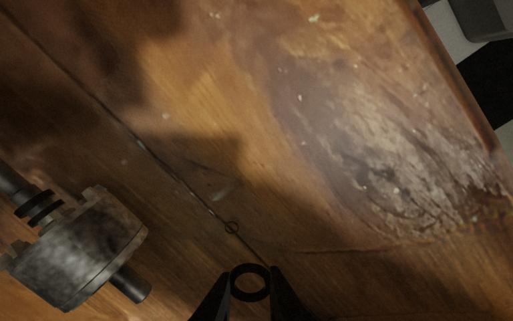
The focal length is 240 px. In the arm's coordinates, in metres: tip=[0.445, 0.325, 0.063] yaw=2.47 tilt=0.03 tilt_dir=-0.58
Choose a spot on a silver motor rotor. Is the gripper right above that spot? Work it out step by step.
Silver motor rotor: at (100, 249)
Going straight down, the gripper lands at: (253, 218)
Gap right in the image ~ -0.069 m
Gap up in the image ~ 0.009 m, ignoring height (the point only appears below the landing spot because of the viewpoint)
Image right, in the arm's axes = (cos(yaw), sin(yaw)) = (cos(2.47), sin(2.47)) = (-0.783, 0.622)
Image up, in the arm's axes = (-sin(yaw), cos(yaw)) = (-0.622, -0.783)
Move = gap right * image right + gap up * image up = -0.069 * (-0.783, 0.622) + 0.009 * (-0.622, -0.783) = (0.048, -0.050) m
Target = tip + move = (0.445, 0.325) + (0.048, -0.050) = (0.493, 0.275) m
Distance to move = sqrt(0.048**2 + (-0.050)**2) = 0.069 m
Lined up (within 0.02 m)? 0.069 >= 0.02, so no
